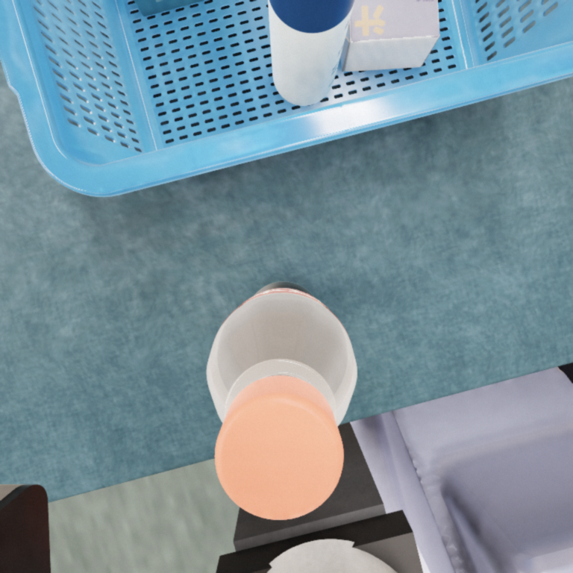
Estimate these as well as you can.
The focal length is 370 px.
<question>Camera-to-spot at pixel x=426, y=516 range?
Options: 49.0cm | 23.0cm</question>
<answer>49.0cm</answer>
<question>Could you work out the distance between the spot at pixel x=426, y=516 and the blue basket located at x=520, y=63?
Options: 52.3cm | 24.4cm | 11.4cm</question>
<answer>52.3cm</answer>
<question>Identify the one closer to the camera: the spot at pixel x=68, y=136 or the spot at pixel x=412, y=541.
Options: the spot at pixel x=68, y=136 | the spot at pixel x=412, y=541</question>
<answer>the spot at pixel x=68, y=136</answer>
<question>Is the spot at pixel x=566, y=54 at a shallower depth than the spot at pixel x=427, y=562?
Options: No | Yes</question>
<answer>Yes</answer>
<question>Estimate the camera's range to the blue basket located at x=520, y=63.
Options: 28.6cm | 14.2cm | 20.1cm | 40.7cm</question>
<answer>20.1cm</answer>
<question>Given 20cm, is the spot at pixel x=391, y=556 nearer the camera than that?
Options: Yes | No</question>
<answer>No</answer>
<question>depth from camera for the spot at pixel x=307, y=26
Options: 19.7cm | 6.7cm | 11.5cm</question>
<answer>19.7cm</answer>
